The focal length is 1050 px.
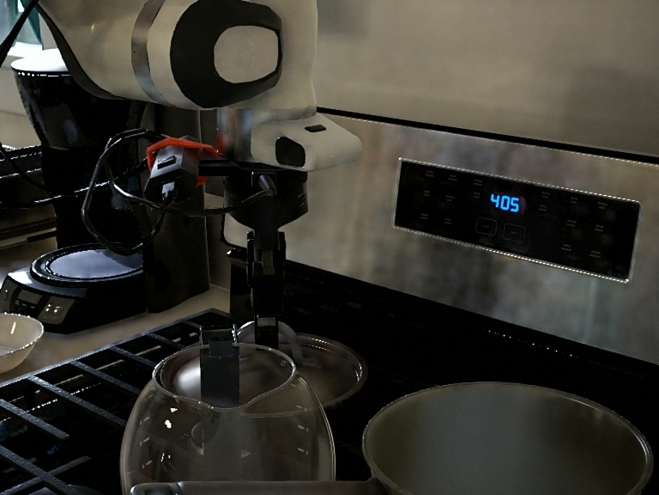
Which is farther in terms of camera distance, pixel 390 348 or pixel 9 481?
pixel 390 348

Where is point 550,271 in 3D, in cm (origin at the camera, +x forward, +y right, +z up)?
(92.7, 19.6, -2.2)

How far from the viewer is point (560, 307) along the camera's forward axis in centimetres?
92.3

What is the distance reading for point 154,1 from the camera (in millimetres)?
811

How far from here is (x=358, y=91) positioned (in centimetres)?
122.9

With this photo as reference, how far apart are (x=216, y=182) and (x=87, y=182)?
0.573 ft

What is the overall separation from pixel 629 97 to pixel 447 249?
0.739 feet

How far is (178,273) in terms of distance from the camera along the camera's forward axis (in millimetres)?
1329

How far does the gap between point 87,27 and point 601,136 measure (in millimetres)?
501

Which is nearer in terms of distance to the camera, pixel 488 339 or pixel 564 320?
pixel 564 320

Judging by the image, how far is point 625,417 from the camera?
3.023 feet

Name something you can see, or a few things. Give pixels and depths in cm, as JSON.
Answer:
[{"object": "stove grate", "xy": [51, 375], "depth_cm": 105.7}]

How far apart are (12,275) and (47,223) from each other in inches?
8.80

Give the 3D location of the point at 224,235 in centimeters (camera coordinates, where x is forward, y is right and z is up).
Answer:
(120.6, -12.1, 1.4)

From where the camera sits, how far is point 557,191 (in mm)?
920

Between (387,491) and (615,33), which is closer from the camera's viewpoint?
(387,491)

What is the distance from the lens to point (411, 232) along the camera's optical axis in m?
1.026

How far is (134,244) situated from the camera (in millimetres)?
1411
